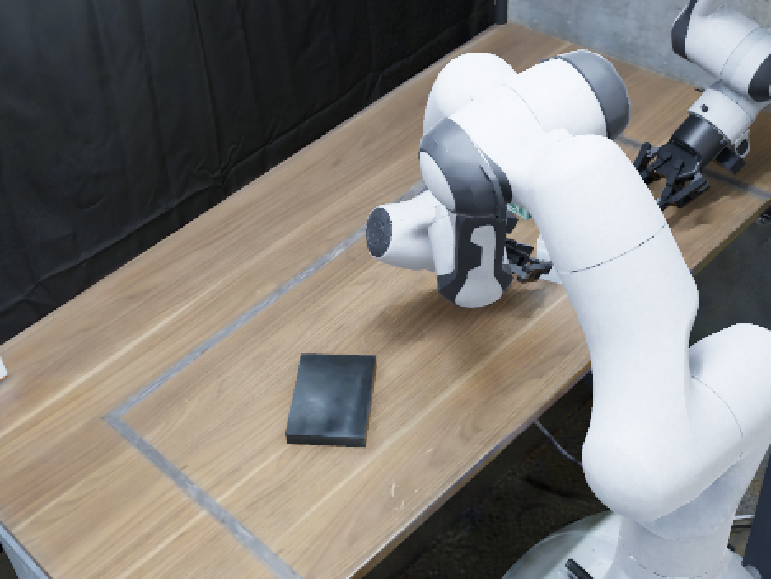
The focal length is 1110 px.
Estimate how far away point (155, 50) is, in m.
1.786
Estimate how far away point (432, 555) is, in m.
2.432
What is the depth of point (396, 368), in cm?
166.7
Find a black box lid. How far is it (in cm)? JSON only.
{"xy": [346, 395], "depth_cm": 161.0}
